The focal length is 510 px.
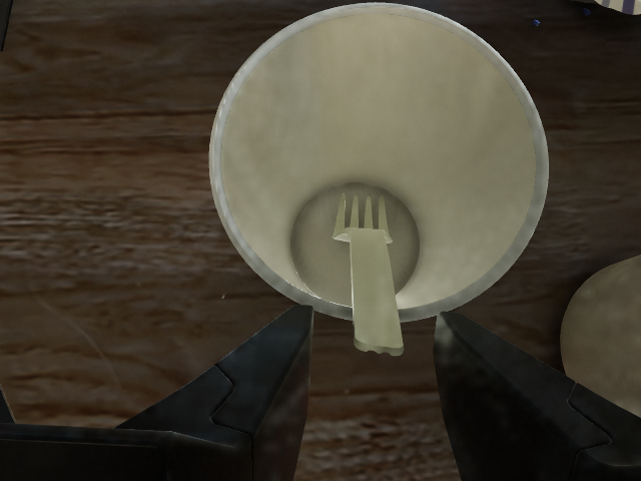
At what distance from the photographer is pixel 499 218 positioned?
15.1 cm

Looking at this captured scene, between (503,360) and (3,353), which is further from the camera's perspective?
(3,353)

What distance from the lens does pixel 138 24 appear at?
27.5 cm

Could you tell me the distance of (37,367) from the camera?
0.767ft

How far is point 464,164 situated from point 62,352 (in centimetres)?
19.3

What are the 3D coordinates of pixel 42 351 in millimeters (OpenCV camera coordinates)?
(-127, 51, 236)

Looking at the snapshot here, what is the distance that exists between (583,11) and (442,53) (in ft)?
0.560

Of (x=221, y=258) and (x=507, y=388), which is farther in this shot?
(x=221, y=258)

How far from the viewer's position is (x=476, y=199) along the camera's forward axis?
0.570 ft

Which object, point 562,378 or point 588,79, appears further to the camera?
point 588,79

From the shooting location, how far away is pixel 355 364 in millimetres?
233

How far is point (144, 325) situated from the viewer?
0.780ft

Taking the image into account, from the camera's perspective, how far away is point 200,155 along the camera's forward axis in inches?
10.11

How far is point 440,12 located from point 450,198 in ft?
0.432

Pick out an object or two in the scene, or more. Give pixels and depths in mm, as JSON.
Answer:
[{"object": "cream fork", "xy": [386, 336], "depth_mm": 101}]

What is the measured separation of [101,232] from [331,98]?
13.7 centimetres

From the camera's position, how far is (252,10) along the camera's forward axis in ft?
0.905

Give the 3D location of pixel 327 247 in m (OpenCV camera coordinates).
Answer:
(0.003, 0.003, 0.236)
